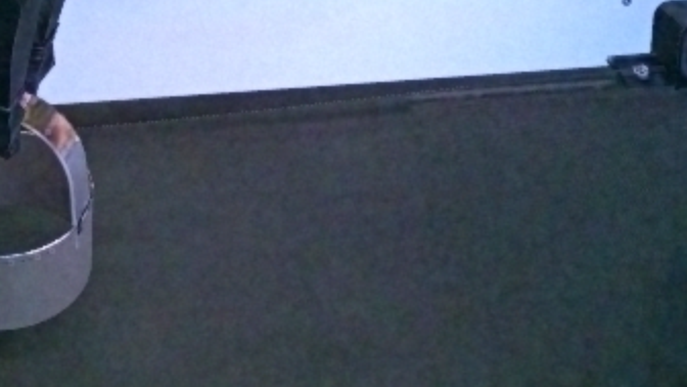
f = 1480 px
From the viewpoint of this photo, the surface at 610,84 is sixty-three centimetres away.
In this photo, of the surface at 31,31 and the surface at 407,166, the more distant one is the surface at 407,166.
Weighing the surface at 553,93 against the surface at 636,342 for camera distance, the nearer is the surface at 636,342.
